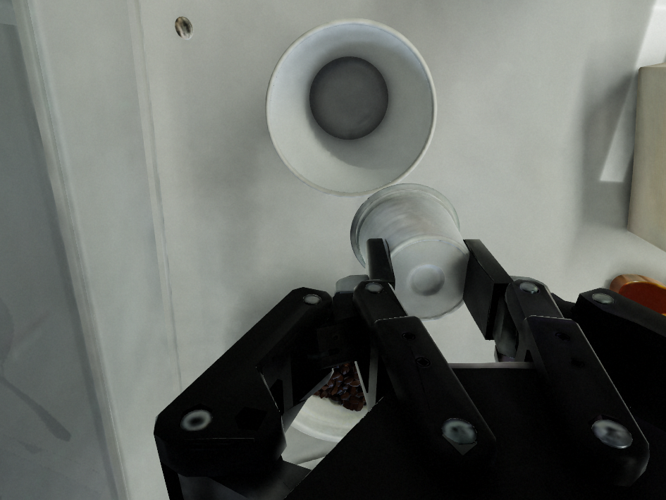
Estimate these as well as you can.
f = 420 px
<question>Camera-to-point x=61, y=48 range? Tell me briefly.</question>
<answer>The distance from the camera to point x=61, y=48 is 23.6 cm.</answer>
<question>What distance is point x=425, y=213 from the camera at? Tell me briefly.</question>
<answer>Point x=425, y=213 has a depth from the camera of 16.8 cm.</answer>
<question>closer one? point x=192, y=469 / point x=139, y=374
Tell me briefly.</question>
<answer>Between point x=139, y=374 and point x=192, y=469, the nearer to the camera turns out to be point x=192, y=469.</answer>
